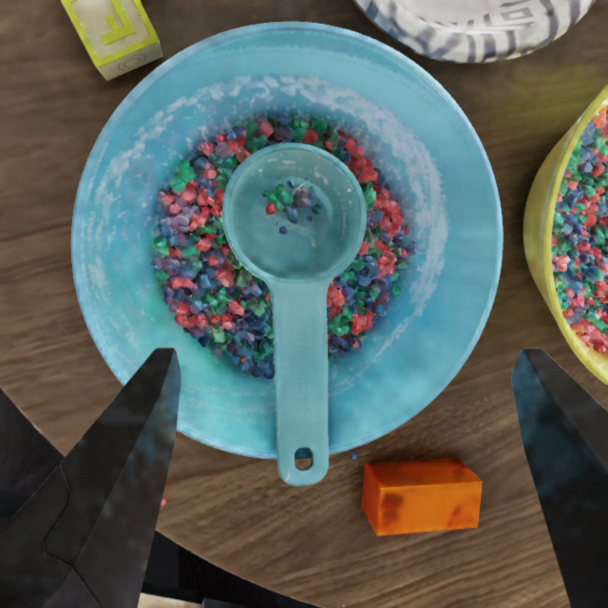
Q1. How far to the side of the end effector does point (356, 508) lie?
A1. right: 2.1 cm

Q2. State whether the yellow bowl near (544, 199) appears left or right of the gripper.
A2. right

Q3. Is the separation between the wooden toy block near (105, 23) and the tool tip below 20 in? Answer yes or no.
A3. yes

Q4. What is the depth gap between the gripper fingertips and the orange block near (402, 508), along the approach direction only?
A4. 6.0 cm

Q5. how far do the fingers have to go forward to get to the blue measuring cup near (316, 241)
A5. 13.4 cm

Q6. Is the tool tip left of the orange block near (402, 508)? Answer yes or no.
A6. yes

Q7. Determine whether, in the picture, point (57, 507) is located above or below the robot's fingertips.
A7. below

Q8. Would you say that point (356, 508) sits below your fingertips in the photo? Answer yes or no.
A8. yes

